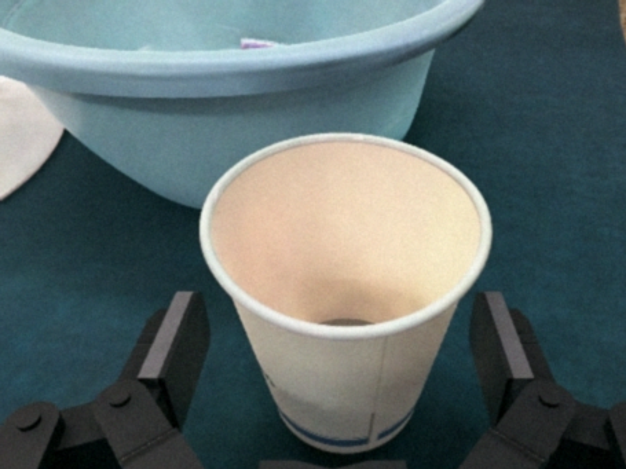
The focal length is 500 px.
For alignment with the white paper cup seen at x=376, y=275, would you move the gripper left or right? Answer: Right.
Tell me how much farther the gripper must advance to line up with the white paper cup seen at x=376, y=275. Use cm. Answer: Approx. 2.1 cm.
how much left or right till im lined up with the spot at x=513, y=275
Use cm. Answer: 7.8 cm right.
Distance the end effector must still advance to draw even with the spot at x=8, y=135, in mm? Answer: Approx. 147 mm.
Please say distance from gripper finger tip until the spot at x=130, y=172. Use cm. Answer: Approx. 13.4 cm.
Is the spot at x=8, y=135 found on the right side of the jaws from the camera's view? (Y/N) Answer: N.
